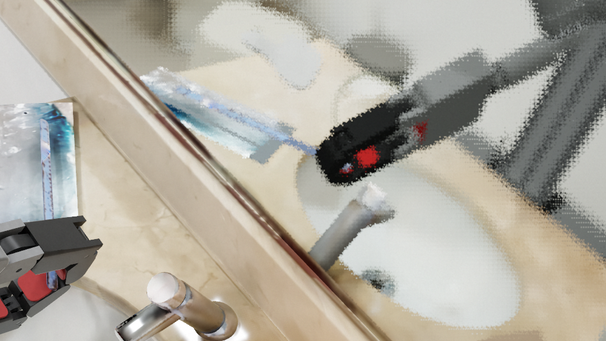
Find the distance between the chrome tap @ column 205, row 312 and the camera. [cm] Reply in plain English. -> That's 74.4 cm.
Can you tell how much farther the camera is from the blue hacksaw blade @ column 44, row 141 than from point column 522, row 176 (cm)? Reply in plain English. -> About 38.2 cm further away.
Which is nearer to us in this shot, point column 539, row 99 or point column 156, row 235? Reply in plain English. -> The nearer one is point column 539, row 99.
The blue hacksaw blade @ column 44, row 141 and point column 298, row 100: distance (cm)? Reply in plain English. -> It comes to 39.9 cm.
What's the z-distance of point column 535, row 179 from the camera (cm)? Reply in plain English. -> Its depth is about 51.8 cm.
